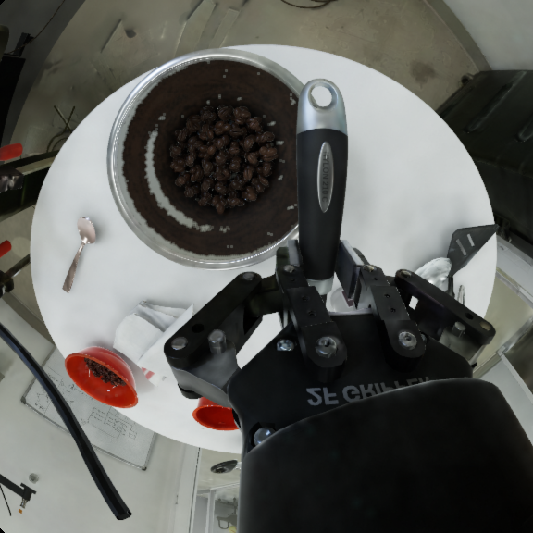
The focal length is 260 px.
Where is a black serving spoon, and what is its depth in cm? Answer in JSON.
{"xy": [320, 130], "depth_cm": 12.2}
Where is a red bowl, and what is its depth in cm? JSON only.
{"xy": [79, 372], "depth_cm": 39.7}
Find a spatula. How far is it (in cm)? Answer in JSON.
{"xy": [481, 235], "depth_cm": 26.9}
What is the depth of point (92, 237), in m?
0.297
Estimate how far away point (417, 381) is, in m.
0.065
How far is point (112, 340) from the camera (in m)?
0.395
